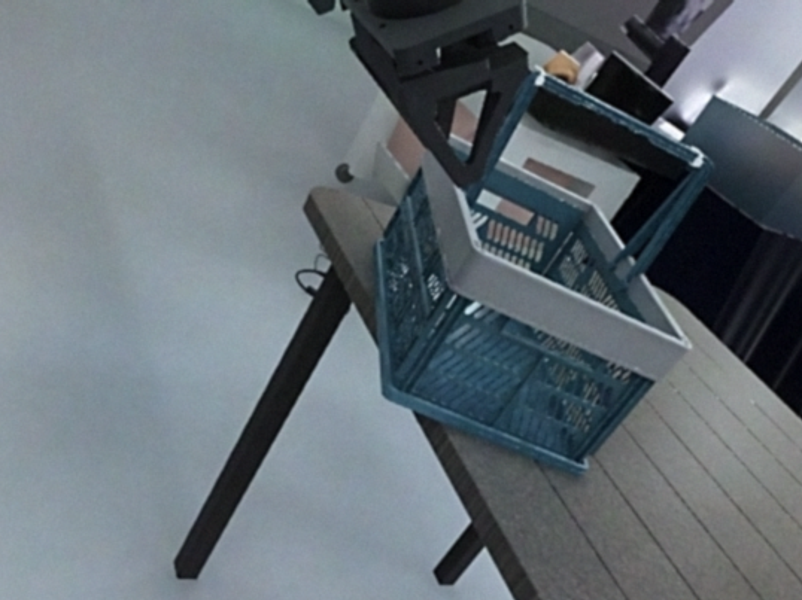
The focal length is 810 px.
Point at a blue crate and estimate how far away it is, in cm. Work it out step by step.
Position in the image: (450, 344)
Opposite edges: (463, 430), (627, 114)
Size in the image = √((627 - 463)² + (430 - 114)²) = 356 px
True size ≈ 29.7 cm
Distance = focal length · true size / size in the image = 810 · 29.7 / 356 = 67.6 cm
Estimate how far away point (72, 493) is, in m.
1.328
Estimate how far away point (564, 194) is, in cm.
86.7
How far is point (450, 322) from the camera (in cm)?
63.3
